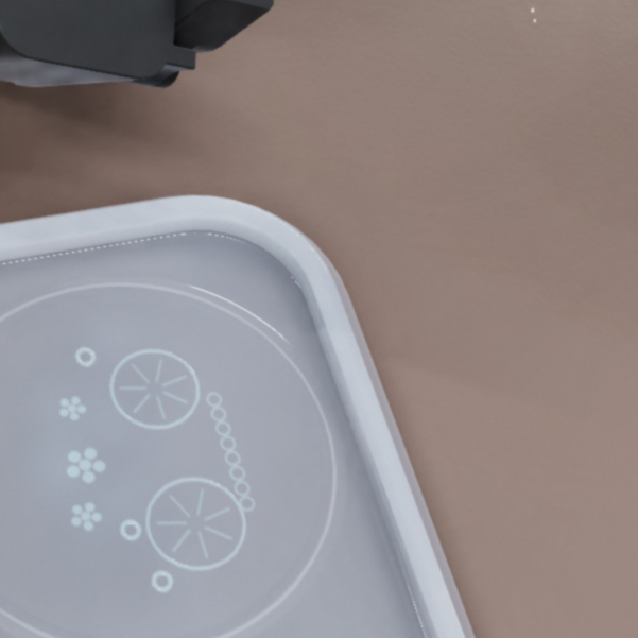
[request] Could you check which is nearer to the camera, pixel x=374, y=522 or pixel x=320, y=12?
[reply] pixel x=374, y=522
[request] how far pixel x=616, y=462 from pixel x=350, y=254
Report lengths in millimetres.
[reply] 79 millimetres
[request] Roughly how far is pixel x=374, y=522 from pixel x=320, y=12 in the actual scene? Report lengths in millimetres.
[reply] 144 millimetres
